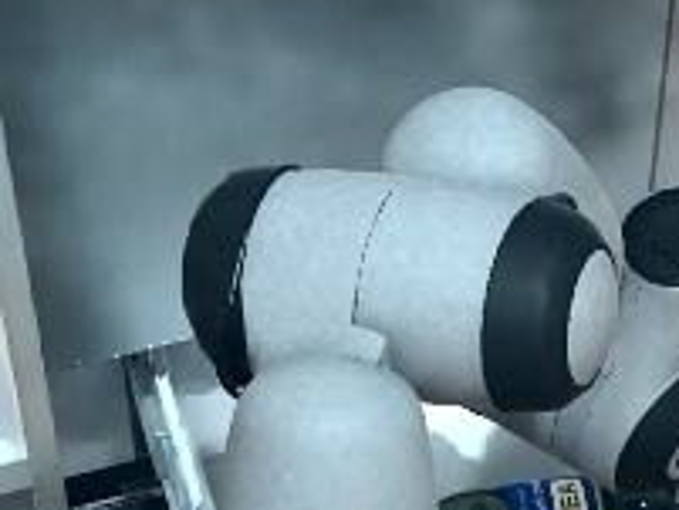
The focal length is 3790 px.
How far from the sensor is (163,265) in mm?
2363

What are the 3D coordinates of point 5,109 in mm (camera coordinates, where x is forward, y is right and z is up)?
(2168, -189, 82)

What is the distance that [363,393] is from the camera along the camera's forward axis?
1780 millimetres

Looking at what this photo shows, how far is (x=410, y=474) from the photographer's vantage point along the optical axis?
1786 millimetres

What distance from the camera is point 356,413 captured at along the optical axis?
5.812ft

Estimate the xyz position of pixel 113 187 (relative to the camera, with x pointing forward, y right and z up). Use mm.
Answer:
(2270, -134, 40)

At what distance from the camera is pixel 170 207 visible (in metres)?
2.31

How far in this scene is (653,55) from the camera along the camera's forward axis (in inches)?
90.83

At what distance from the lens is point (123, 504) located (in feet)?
8.92

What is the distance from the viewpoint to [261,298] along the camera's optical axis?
1.84 m

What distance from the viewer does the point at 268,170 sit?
1.88m

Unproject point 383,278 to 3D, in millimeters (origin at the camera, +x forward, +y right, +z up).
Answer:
(1815, 21, -11)
